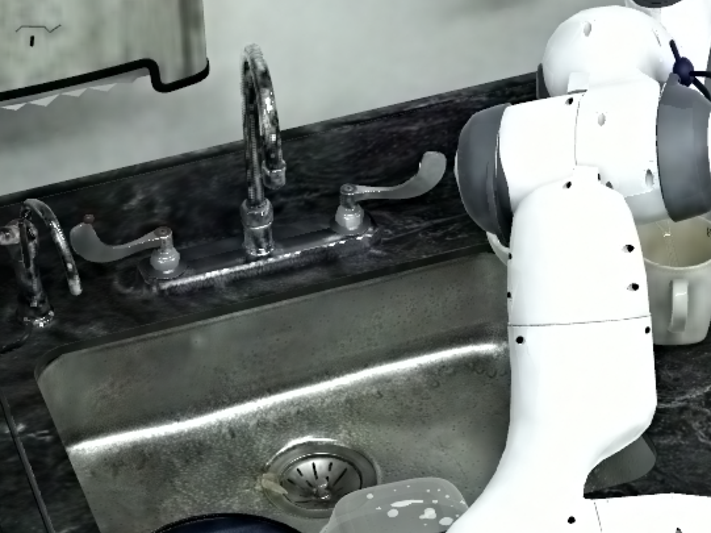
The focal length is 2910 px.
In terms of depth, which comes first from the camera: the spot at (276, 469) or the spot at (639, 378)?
the spot at (639, 378)
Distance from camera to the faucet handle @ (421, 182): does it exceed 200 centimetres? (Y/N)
Y
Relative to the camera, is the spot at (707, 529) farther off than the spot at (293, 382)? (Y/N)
N
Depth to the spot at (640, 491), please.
roughly 273 centimetres
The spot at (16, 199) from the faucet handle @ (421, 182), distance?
roughly 42 centimetres
